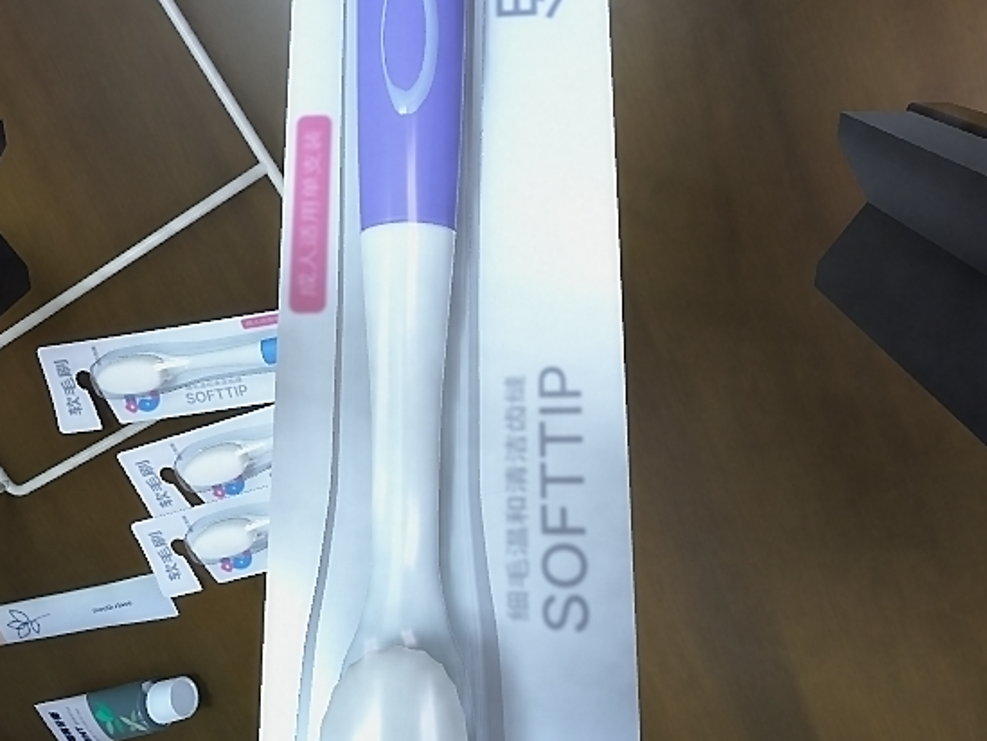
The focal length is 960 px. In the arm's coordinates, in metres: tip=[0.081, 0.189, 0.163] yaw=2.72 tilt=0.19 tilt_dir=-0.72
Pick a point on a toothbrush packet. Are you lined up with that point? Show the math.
Toothbrush packet: at (234, 468)
Going straight down, the gripper lands at: (550, 53)
Offset right in the picture ≈ -0.130 m
Offset up in the picture ≈ -0.174 m
Picture right, in the arm's axes = (cos(yaw), sin(yaw)) = (cos(2.72), sin(2.72)) = (-0.912, 0.409)
Picture up, in the arm's axes = (-sin(yaw), cos(yaw)) = (-0.409, -0.912)
Move = offset right · picture right + offset up · picture up = -0.130 · (-0.912, 0.409) + (-0.174) · (-0.409, -0.912) = (0.190, 0.106) m
Target = tip + move = (0.081, 0.189) + (0.190, 0.106) = (0.271, 0.295) m
Distance to move = √(0.190² + 0.106²) = 0.218 m
Lined up (within 0.02 m)? 0.218 ≥ 0.02, so no
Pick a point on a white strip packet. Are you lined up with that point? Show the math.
White strip packet: at (126, 607)
Going straight down, the gripper lands at: (550, 53)
Offset right in the picture ≈ -0.200 m
Offset up in the picture ≈ -0.265 m
Picture right, in the arm's axes = (cos(yaw), sin(yaw)) = (cos(2.72), sin(2.72)) = (-0.912, 0.409)
Picture up, in the arm's axes = (-sin(yaw), cos(yaw)) = (-0.409, -0.912)
Move = offset right · picture right + offset up · picture up = -0.200 · (-0.912, 0.409) + (-0.265) · (-0.409, -0.912) = (0.291, 0.160) m
Target = tip + move = (0.081, 0.189) + (0.291, 0.160) = (0.372, 0.349) m
Distance to move = √(0.291² + 0.160²) = 0.332 m
Lined up (within 0.02 m)? 0.332 ≥ 0.02, so no
